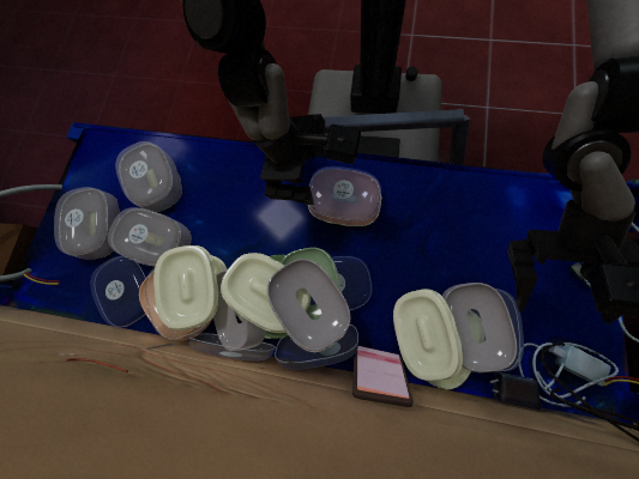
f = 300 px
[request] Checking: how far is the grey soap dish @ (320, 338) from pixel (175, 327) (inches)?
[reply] Around 9.3 inches, point to point.
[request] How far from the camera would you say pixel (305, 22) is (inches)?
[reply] It's about 56.2 inches away.
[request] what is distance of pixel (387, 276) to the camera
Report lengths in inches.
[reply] I'd say 21.1 inches.
